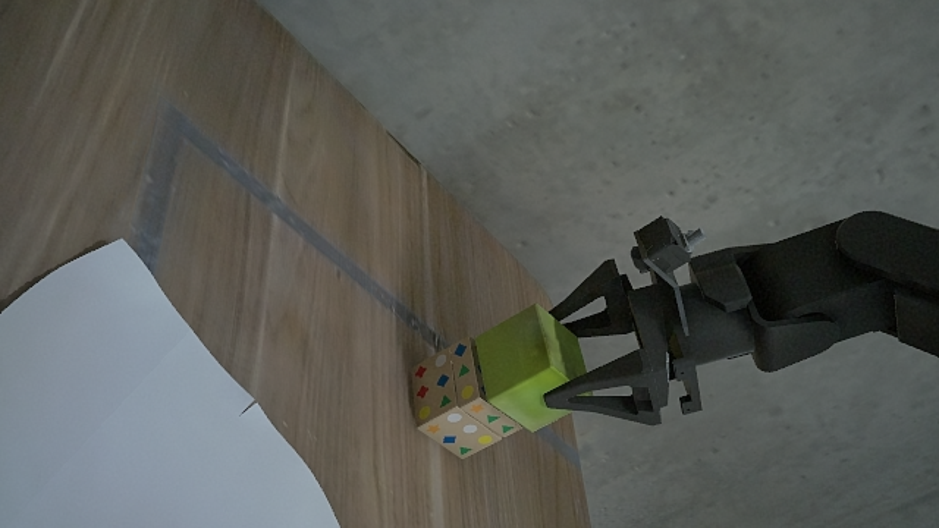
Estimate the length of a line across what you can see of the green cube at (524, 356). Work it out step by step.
Real size ≈ 7.8 cm
Endpoints: (504, 321), (560, 417)
Apparent size = √((560 - 504)² + (417 - 321)²) = 111 px
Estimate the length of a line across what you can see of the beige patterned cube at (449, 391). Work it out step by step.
Real size ≈ 7.4 cm
Endpoints: (431, 358), (481, 448)
Apparent size = √((481 - 431)² + (448 - 358)²) = 103 px
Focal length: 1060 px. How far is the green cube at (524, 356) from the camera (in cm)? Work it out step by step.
Distance from the camera = focal length · real size / apparent size = 1060 · 7.8 / 111 = 74.5 cm
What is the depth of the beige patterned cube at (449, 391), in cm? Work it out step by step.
Distance from the camera = focal length · real size / apparent size = 1060 · 7.4 / 103 = 76.2 cm
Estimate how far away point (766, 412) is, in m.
1.288
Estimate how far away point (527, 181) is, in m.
1.026
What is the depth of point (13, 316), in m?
0.477
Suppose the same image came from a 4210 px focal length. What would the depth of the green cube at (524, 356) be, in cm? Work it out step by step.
Distance from the camera = focal length · real size / apparent size = 4210 · 7.8 / 111 = 295.8 cm
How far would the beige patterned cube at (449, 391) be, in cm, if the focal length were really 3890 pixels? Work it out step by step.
Distance from the camera = focal length · real size / apparent size = 3890 · 7.4 / 103 = 279.5 cm
